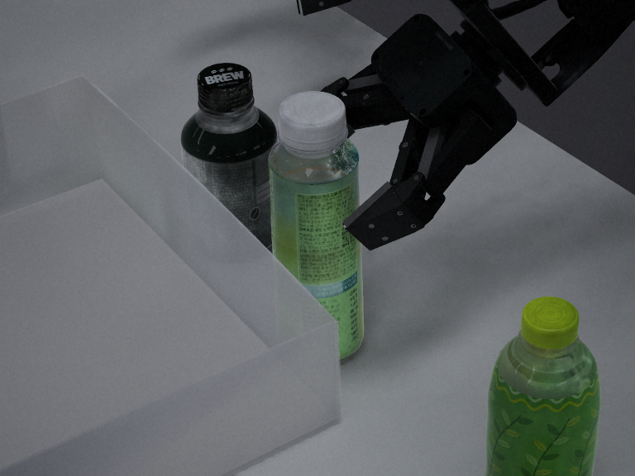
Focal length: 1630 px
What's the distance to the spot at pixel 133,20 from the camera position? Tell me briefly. The camera sees the spot at pixel 133,20 at a depth of 141.0 cm.
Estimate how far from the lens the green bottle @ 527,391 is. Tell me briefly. The green bottle @ 527,391 lies at roughly 85.0 cm from the camera.
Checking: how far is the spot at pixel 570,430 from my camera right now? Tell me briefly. From the lens, the spot at pixel 570,430 is about 85.8 cm away.
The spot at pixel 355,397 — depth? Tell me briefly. The depth of the spot at pixel 355,397 is 102.3 cm.
